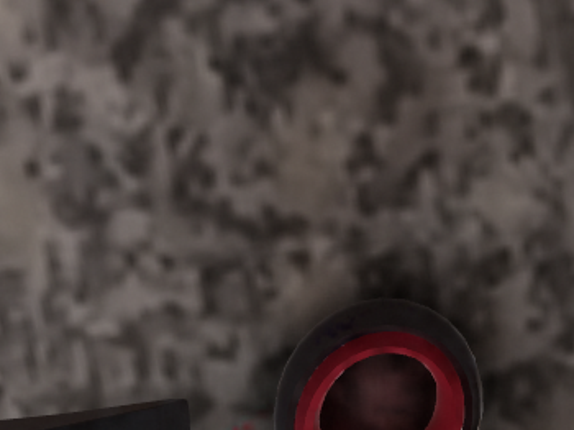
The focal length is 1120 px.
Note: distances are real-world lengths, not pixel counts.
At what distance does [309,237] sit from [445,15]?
3.9cm

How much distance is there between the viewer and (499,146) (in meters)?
0.164

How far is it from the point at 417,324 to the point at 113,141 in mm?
53

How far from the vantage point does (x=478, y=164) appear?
16.5cm

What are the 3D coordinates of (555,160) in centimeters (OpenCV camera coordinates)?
(4.0, -0.8, 16.4)

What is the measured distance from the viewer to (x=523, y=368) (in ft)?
0.567

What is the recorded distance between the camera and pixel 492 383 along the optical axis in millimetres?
174

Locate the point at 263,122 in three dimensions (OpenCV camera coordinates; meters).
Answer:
(-0.003, -0.014, 0.167)

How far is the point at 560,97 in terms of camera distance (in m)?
0.162

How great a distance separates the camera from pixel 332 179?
16.8cm

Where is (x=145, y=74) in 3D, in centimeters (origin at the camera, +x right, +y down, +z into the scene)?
(-2.1, -2.1, 16.6)

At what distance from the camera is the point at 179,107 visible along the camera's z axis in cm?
16.7

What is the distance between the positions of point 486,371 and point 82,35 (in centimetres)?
8.0

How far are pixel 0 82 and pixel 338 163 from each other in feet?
0.168

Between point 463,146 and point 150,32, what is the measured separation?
4.9 cm

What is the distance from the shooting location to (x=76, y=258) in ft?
0.573

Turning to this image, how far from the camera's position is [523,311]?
0.559 feet
